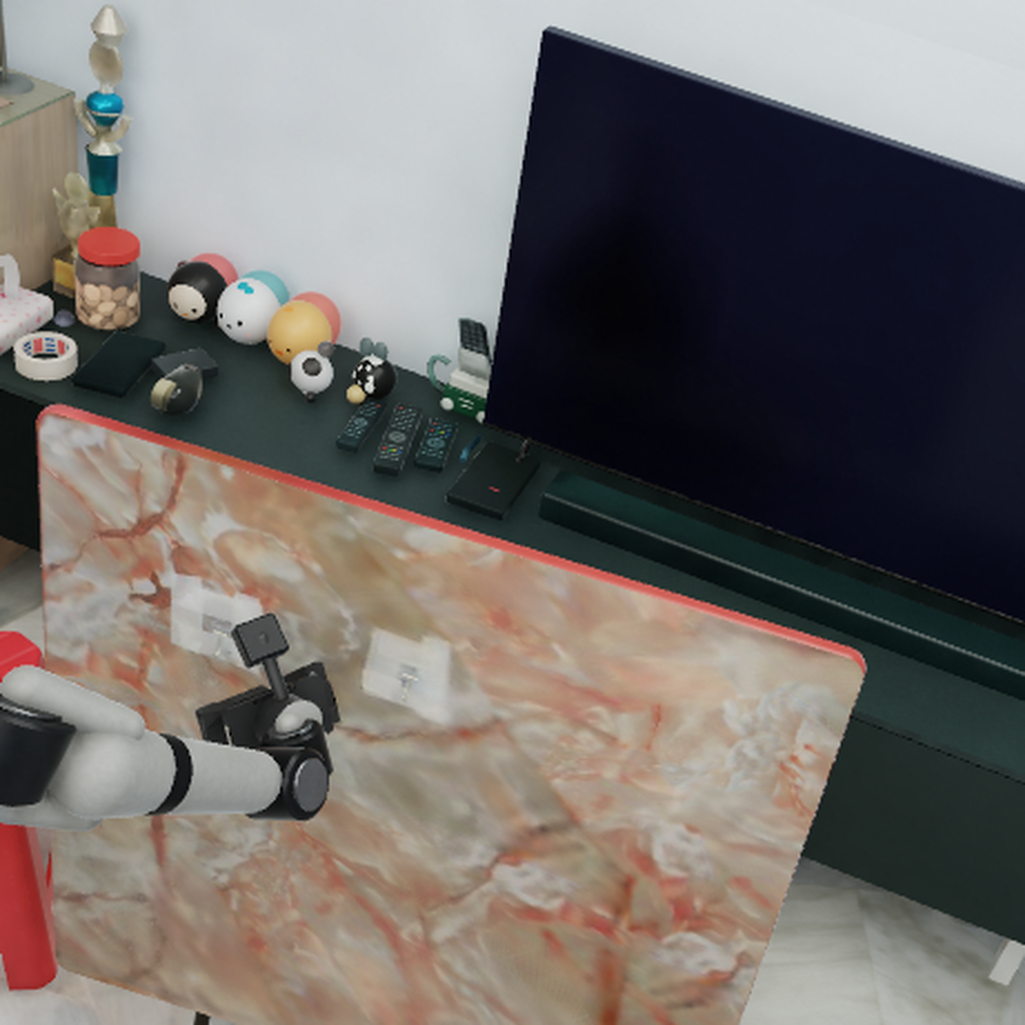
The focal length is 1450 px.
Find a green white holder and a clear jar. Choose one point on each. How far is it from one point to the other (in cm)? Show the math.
Green white holder: pixel (472, 359), depth ≈ 257.8 cm
Clear jar: pixel (110, 285), depth ≈ 253.6 cm
Gap in the image plane ≈ 63.8 cm
Depth gap = 257.8 - 253.6 = 4.2 cm
Straight-line distance = √(gap in the image plane² + depth gap²) = √(63.8² + 4.2²) = 63.9 cm
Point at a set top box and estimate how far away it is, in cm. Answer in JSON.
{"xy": [490, 492], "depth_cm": 242.8}
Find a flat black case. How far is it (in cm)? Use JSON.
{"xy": [103, 367], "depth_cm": 246.9}
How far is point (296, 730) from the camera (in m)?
1.337
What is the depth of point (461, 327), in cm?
257.5
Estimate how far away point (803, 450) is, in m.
2.378
